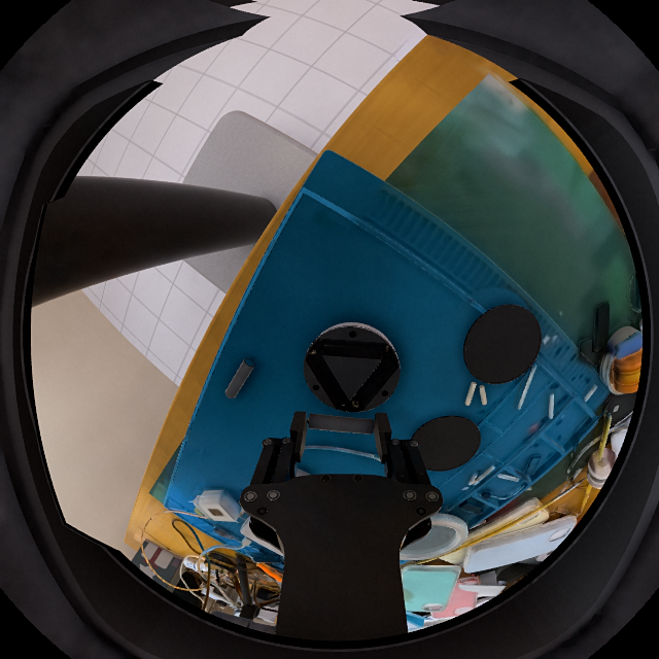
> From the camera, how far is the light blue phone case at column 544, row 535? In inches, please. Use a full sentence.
Seen from the camera, the light blue phone case at column 544, row 535 lies at a depth of 9.4 in.
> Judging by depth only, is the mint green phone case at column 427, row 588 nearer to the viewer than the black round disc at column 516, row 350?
no
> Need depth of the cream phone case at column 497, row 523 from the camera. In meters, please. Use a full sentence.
The distance from the camera to the cream phone case at column 497, row 523 is 0.254 m.
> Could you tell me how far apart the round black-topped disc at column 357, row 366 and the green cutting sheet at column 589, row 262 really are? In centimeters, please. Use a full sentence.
The distance separating the round black-topped disc at column 357, row 366 and the green cutting sheet at column 589, row 262 is roughly 20.5 cm.
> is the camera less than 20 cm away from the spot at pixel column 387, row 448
yes
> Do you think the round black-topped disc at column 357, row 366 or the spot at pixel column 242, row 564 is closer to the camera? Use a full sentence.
The round black-topped disc at column 357, row 366 and the spot at pixel column 242, row 564 differ in depth, and the closer of them is the round black-topped disc at column 357, row 366.
